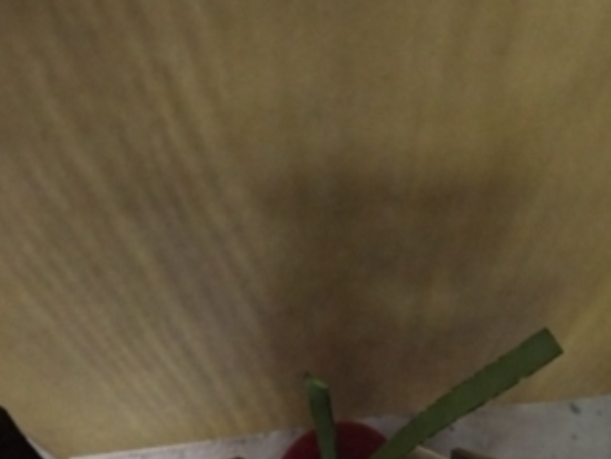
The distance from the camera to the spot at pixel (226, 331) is 5 inches.
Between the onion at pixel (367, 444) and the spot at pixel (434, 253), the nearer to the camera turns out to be the spot at pixel (434, 253).
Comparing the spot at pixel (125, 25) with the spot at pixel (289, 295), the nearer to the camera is the spot at pixel (125, 25).
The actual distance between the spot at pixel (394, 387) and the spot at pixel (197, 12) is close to 6 inches.
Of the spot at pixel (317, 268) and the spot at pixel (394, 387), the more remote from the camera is the spot at pixel (394, 387).
